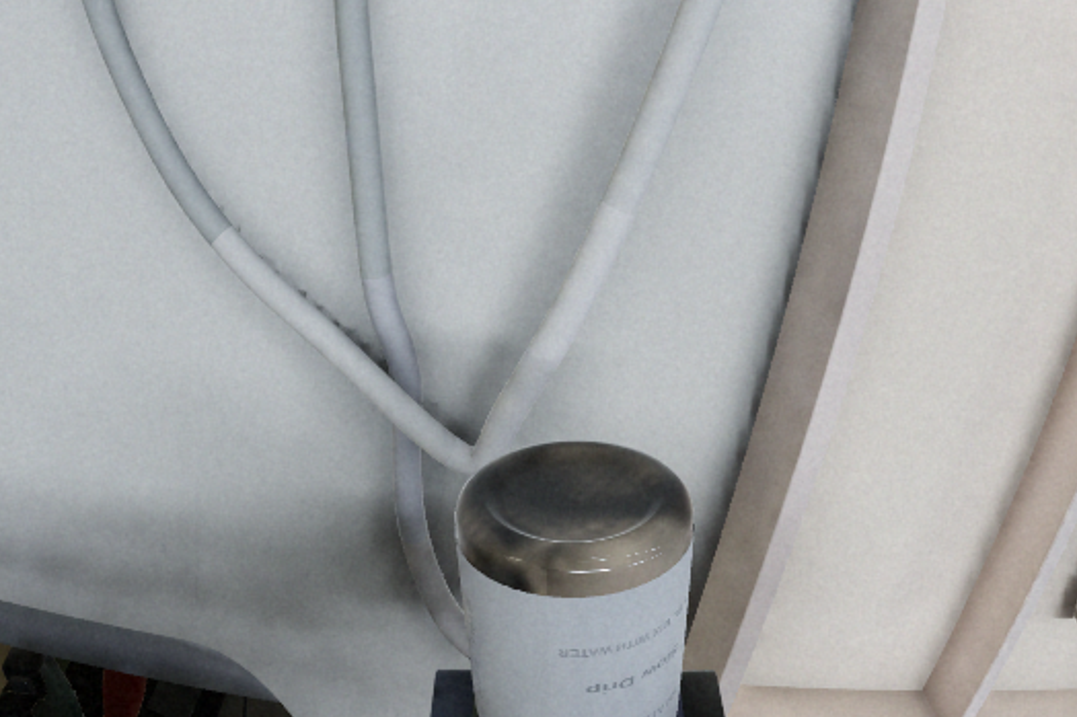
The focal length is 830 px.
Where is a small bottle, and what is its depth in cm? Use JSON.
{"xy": [541, 516], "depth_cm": 7.9}
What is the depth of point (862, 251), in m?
0.159
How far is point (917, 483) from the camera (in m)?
0.214
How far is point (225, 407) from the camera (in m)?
0.205
